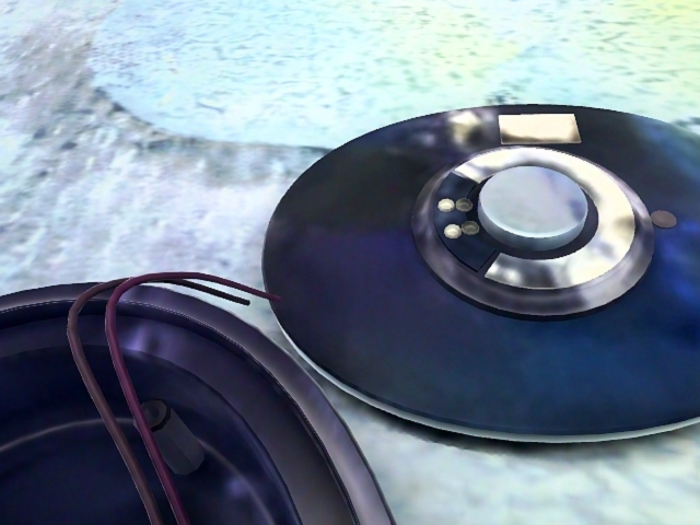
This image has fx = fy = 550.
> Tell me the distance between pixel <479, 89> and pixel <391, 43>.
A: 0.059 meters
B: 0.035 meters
B
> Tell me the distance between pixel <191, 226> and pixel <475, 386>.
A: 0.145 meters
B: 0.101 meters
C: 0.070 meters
C
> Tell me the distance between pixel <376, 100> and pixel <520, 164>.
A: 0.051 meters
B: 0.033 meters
A
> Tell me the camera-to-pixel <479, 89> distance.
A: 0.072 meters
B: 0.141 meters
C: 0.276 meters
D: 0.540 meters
B
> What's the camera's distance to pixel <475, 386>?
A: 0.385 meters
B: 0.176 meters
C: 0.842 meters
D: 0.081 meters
D
